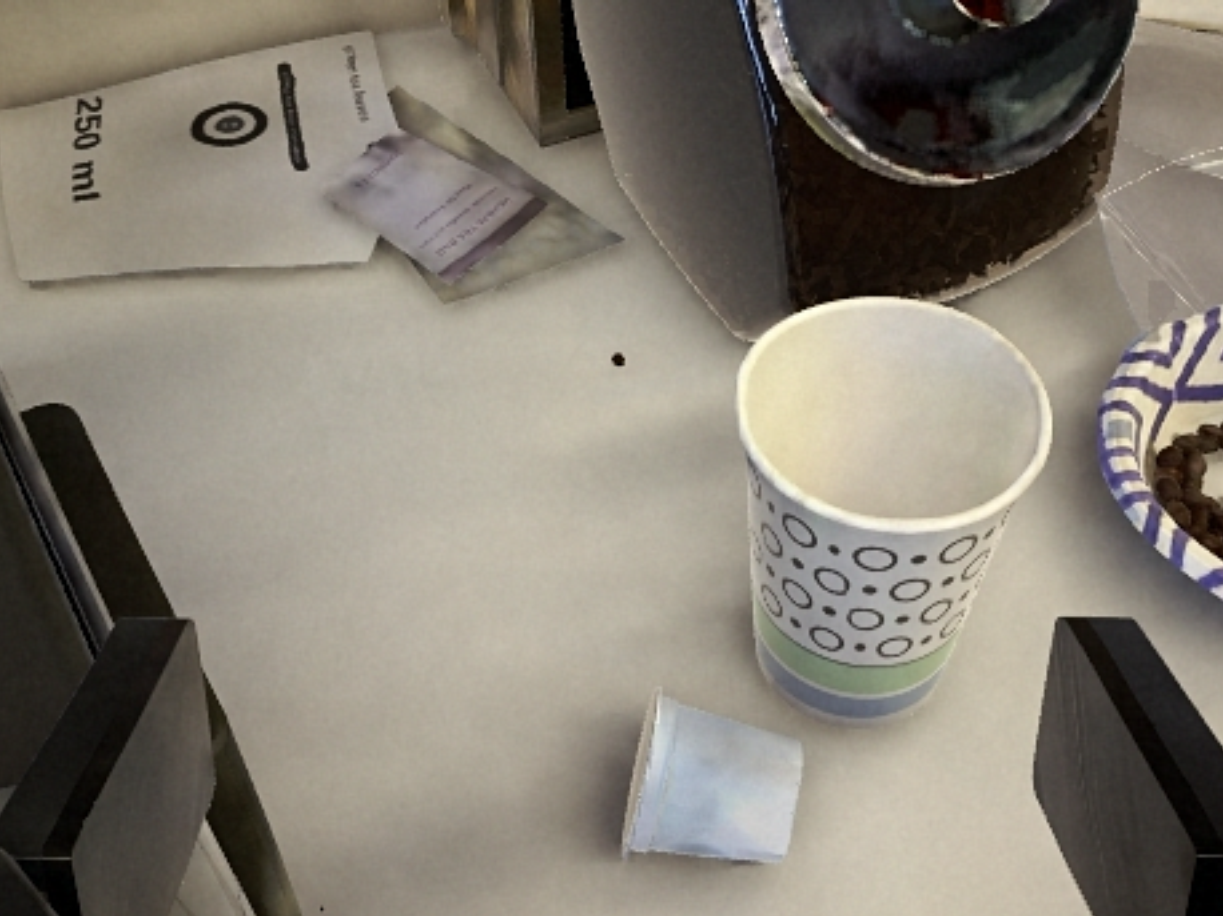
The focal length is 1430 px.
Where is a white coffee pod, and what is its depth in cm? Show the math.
Location: (730, 778)
Opposite edges: (633, 771), (795, 801)
Apparent size = sqrt((795 - 633)^2 + (801 - 771)^2) = 165 px
True size ≈ 4.6 cm
Distance = focal length * true size / apparent size = 1430 * 4.6 / 165 = 39.9 cm
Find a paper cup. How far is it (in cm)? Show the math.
Location: (922, 439)
Opposite edges: (882, 296), (919, 707)
Apparent size = sqrt((919 - 882)^2 + (707 - 296)^2) = 413 px
True size ≈ 12.8 cm
Distance = focal length * true size / apparent size = 1430 * 12.8 / 413 = 44.3 cm
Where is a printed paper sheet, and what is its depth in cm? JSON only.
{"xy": [222, 142], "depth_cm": 64.3}
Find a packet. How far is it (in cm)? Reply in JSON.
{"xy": [527, 249], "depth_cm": 60.0}
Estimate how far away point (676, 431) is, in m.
0.535
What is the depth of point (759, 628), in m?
0.445
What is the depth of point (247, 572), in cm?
49.7
